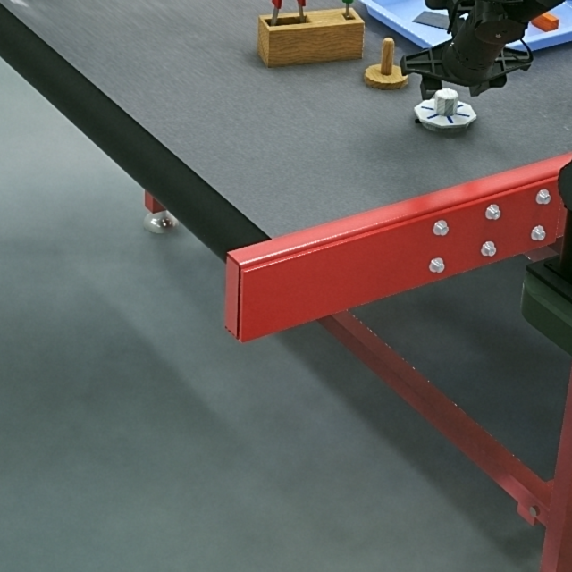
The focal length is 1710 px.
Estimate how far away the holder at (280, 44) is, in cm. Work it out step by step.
Real size ≈ 14.8 cm
Opposite edges: (257, 42), (363, 33)
Size in pixels = √((363 - 257)² + (42 - 33)²) = 106 px
Distance from the camera = focal length × real size / size in pixels = 1710 × 14.8 / 106 = 238.8 cm
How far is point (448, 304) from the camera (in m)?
3.366
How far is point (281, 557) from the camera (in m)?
2.711
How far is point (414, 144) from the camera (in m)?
2.195
